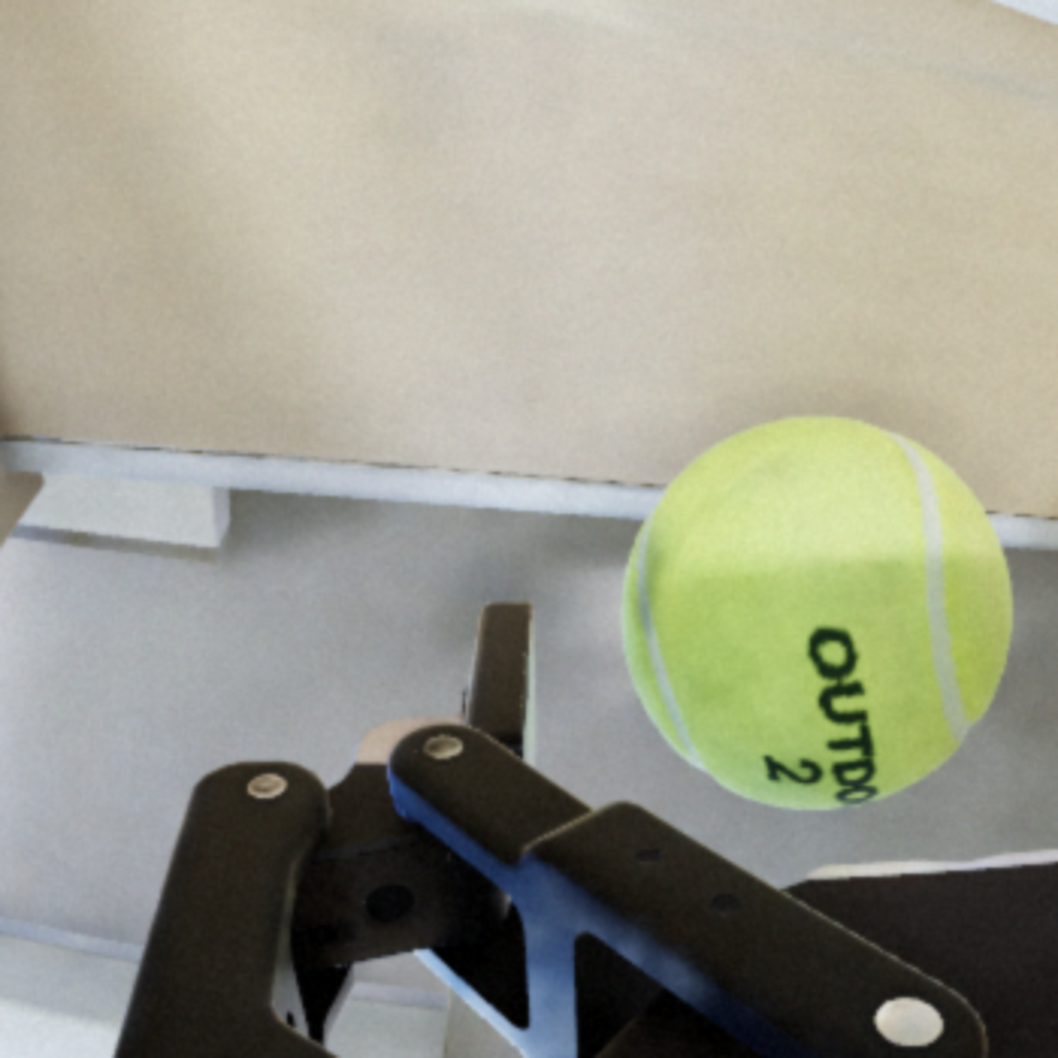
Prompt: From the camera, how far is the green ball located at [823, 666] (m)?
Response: 0.159 m

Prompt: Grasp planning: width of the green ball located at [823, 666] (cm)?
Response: 6.2 cm

